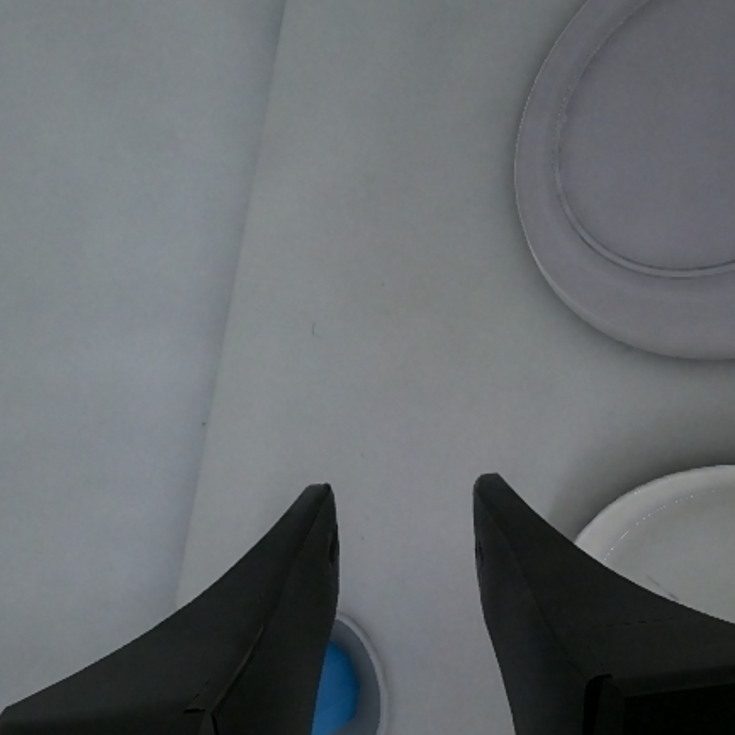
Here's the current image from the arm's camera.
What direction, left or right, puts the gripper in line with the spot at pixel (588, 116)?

right

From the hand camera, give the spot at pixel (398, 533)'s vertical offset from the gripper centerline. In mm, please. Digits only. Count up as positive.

-135

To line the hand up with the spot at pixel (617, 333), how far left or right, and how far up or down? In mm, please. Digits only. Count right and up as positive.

(97, 5)

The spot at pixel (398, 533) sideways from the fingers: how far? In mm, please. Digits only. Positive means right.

-3

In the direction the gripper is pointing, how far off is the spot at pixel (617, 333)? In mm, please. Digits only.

124

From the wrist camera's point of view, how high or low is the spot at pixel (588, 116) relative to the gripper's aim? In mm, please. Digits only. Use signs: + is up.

98

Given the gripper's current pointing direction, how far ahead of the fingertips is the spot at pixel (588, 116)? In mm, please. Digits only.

152

